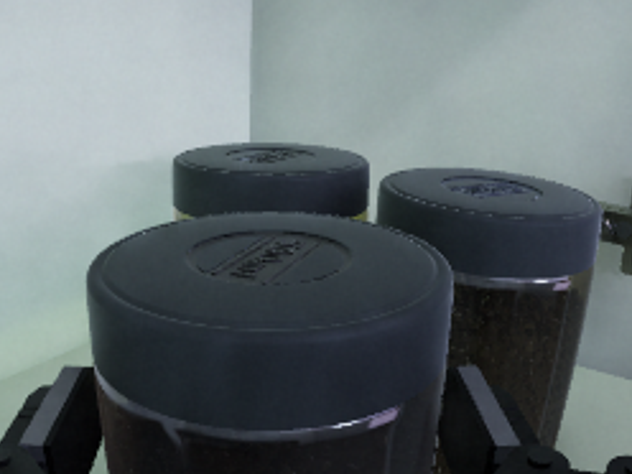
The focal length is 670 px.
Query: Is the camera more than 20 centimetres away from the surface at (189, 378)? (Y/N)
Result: N
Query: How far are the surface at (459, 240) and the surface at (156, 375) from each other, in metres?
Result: roughly 0.124 metres
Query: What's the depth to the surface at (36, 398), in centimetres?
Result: roughly 13.8 centimetres
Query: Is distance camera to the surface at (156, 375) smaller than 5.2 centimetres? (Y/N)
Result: N
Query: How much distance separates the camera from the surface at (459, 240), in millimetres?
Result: roughly 217 millimetres
